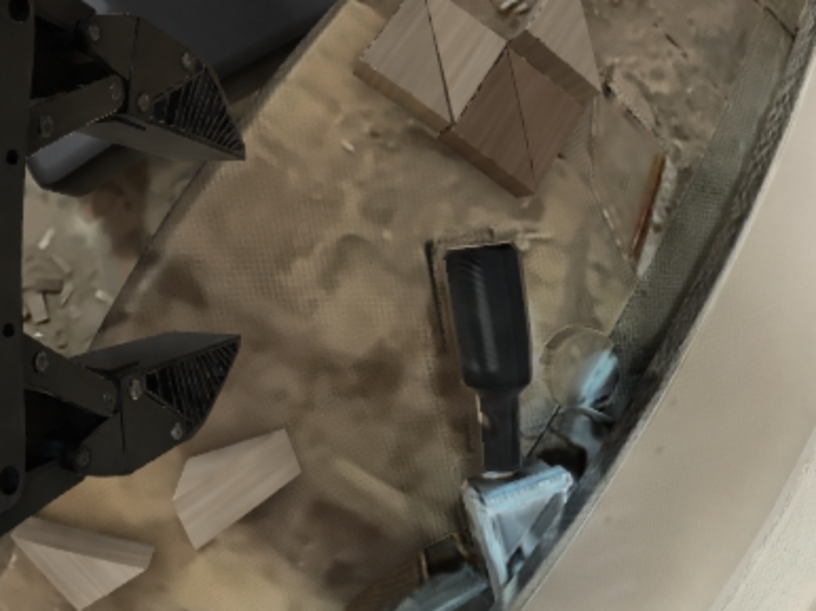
Prompt: Check which is nearer my gripper tips — the pale triangle seen at column 100, row 559 or the brown triangle seen at column 480, row 144.
A) the pale triangle B) the brown triangle
Response: B)

Prompt: am i left of the spot at pixel column 569, row 599
A) Yes B) No
Response: A)

Prompt: fingertips to the spot at pixel column 569, row 599, forward component along the tool axis only?
A) 0.034 meters B) 0.017 meters
Response: A)

